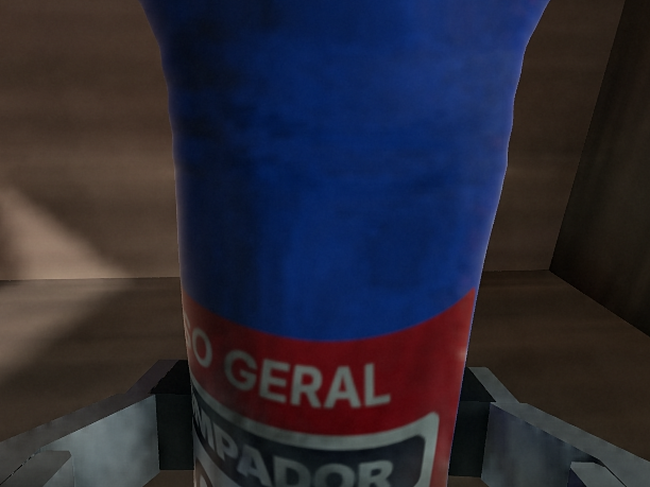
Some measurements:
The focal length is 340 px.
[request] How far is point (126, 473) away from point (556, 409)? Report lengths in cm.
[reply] 22 centimeters
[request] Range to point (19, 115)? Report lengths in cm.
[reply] 28 centimeters
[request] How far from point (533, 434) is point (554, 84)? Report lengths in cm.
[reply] 34 centimeters
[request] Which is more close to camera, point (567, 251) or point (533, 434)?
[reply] point (533, 434)
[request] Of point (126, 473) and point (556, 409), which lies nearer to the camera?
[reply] point (126, 473)
